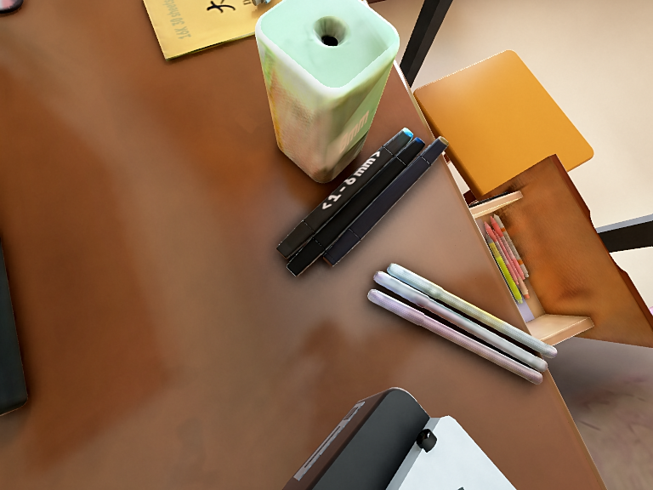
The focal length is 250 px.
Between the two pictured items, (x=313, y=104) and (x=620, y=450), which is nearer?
(x=313, y=104)

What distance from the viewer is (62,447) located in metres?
0.17

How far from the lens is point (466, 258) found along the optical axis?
0.704 feet

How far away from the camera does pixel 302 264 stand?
0.623 feet

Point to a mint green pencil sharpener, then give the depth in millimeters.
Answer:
(334, 54), 128 millimeters

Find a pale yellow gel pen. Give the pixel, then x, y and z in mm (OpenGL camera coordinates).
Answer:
[523, 335], at (154, -71, -194)

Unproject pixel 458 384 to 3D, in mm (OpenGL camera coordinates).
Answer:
(103, -109, -192)

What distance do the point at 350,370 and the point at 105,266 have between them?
20.8 centimetres

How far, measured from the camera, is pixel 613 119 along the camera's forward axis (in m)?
1.21

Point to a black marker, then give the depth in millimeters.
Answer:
(405, 185), 209 millimeters

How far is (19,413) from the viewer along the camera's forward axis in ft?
0.56

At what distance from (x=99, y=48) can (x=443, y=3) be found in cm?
67.0

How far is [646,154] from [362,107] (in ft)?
6.09

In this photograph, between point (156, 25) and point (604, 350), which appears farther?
point (604, 350)

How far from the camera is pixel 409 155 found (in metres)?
0.21

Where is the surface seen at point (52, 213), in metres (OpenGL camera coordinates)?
(-0.222, 0.026, -0.200)

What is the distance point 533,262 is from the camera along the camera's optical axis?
0.46 m

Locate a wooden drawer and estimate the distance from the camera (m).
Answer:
[545, 212], 0.410 m

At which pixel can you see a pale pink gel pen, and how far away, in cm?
(436, 327), 19.1 cm

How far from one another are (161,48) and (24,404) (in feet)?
1.00

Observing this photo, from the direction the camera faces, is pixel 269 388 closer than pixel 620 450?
Yes

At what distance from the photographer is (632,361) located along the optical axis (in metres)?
0.58
